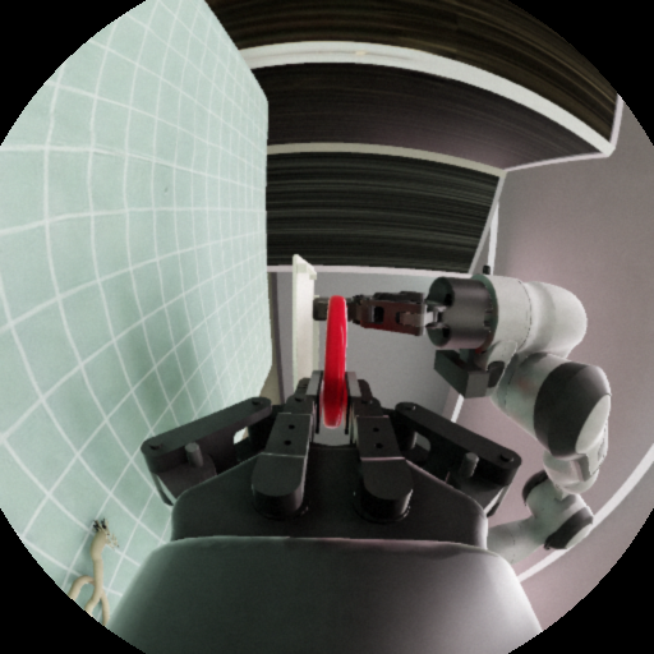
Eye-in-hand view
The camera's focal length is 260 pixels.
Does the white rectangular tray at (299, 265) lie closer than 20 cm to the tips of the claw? Yes
